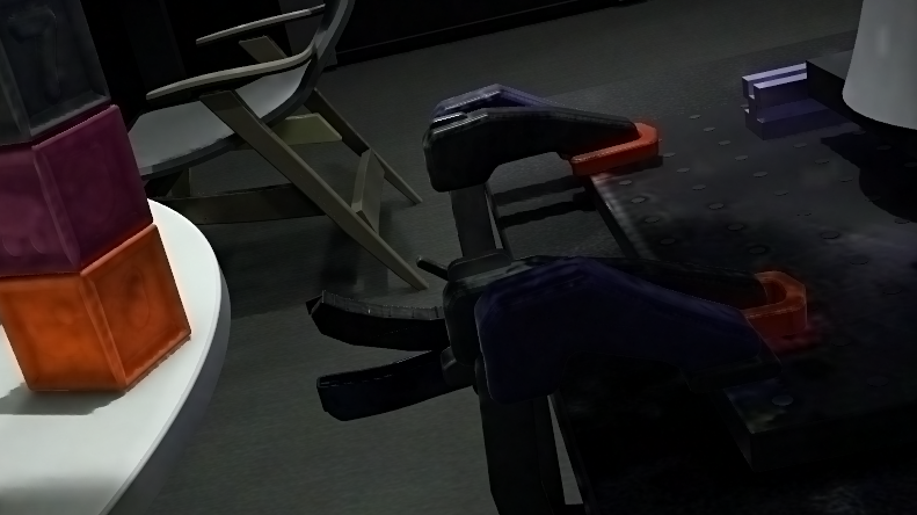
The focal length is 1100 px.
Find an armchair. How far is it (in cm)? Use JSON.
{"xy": [274, 64], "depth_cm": 231.4}
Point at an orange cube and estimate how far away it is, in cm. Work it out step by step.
Position in the image: (142, 319)
Edge pixels: (11, 348), (178, 293)
Span in pixels = sqrt((178 - 11)**2 + (348 - 293)**2) = 176 px
Real span ~ 7.4 cm
Distance = focal length * real span / span in pixels = 1100 * 7.4 / 176 = 46.2 cm
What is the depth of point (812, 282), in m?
0.353
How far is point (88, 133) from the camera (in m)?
0.442
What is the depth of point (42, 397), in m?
0.473
